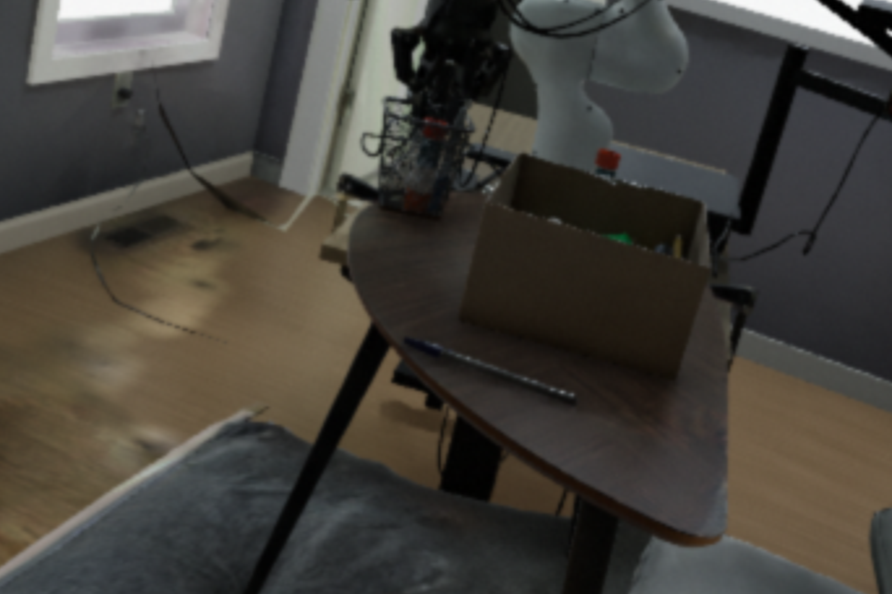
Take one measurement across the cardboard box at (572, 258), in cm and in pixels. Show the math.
True size ≈ 19.8 cm
Opposite edges: (477, 232), (701, 294)
Apparent size = √((701 − 477)² + (294 − 232)²) = 232 px
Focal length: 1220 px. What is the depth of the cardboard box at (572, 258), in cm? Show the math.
Distance = focal length × true size / apparent size = 1220 × 19.8 / 232 = 104.1 cm
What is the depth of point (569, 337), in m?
1.062
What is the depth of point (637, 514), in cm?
82.1
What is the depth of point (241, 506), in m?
1.568
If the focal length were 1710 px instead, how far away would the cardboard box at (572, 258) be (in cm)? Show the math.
Distance = focal length × true size / apparent size = 1710 × 19.8 / 232 = 145.9 cm
